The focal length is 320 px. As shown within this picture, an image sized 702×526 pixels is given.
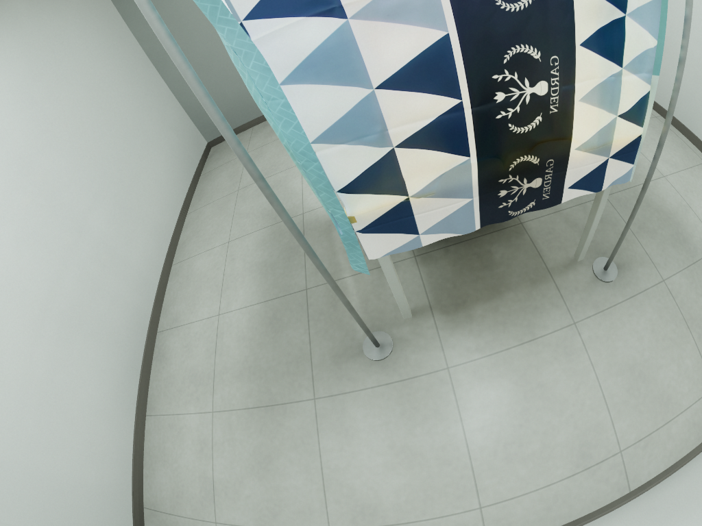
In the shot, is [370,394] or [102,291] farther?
[102,291]

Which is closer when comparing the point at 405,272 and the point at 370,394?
the point at 370,394

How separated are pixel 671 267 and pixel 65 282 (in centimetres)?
324.1

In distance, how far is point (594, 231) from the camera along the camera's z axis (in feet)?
3.537

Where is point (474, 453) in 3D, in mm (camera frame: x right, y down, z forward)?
(469, 721, 989)

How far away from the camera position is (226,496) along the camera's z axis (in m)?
1.141

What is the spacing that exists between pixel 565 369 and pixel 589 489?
0.515 m

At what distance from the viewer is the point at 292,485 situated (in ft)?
3.653

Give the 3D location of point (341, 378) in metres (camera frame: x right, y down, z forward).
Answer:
(-0.041, 0.513, 1.346)

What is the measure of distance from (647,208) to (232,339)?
250.7 cm

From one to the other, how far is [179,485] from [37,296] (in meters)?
1.245

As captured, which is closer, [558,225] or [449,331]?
[449,331]

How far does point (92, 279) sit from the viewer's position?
1482 mm

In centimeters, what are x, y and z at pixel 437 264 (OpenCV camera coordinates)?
(42.6, 0.8, 151.8)

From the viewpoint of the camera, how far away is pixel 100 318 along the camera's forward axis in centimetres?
146.6

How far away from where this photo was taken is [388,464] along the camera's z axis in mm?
1068

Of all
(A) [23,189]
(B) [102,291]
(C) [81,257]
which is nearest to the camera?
(A) [23,189]

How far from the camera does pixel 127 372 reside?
5.046 ft

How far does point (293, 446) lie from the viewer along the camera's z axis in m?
1.221

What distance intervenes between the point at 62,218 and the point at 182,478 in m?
1.635

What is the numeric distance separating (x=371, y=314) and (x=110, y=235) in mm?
1781

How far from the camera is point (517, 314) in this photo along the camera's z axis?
4.068 feet

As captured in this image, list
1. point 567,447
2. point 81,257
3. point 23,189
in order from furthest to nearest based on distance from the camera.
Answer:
point 81,257
point 23,189
point 567,447
